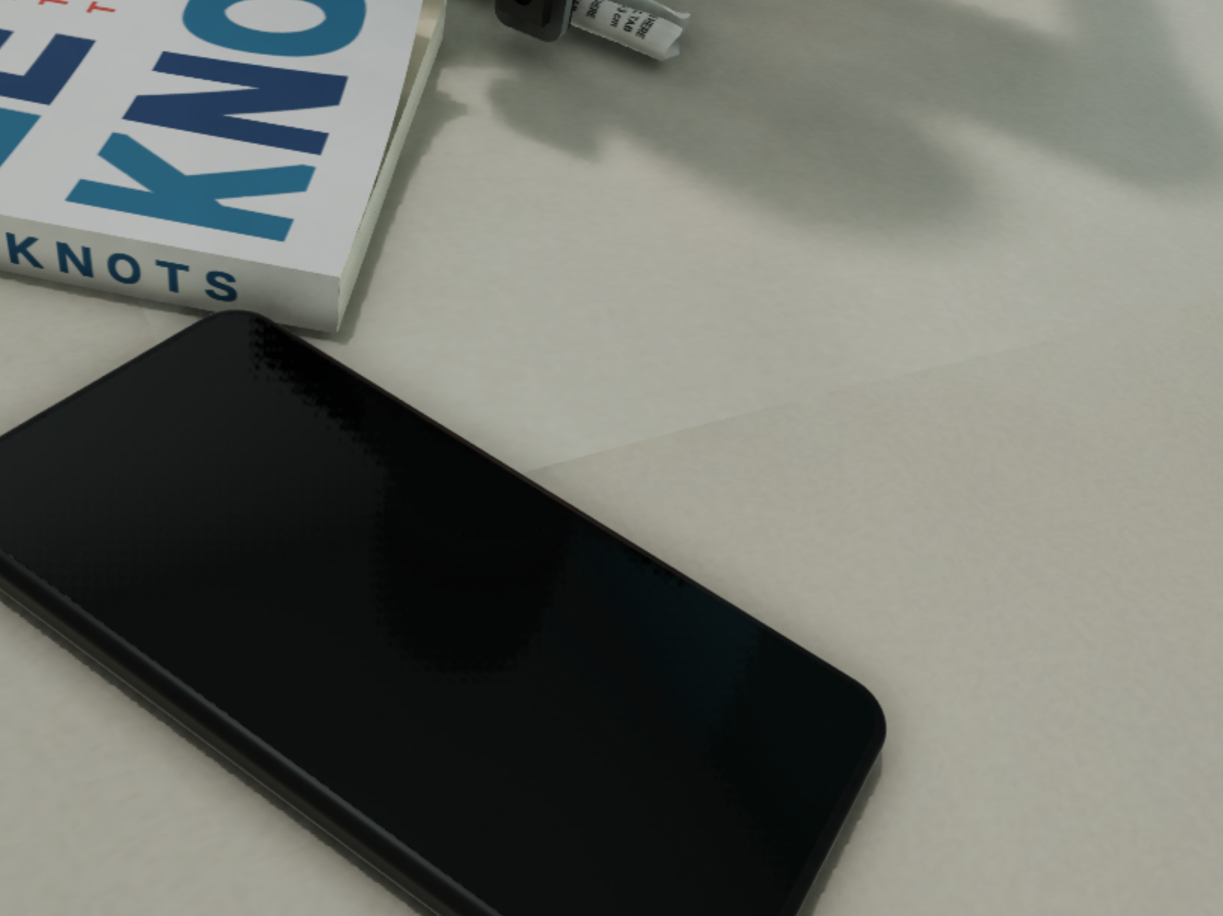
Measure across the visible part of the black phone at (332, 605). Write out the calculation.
Real span ≈ 15.0 cm
Endpoints: (28, 418), (806, 897)
Apparent span = √((806 − 28)² + (897 − 418)²) = 914 px
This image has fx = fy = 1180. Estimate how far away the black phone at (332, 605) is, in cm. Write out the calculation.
Depth = focal length × real span ÷ apparent span = 1180 × 15.0 ÷ 914 = 19.4 cm
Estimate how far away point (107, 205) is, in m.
0.24
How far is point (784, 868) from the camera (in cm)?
17.4
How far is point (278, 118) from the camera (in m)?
0.27
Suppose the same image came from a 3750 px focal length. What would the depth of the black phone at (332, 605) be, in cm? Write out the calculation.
Depth = focal length × real span ÷ apparent span = 3750 × 15.0 ÷ 914 = 61.5 cm
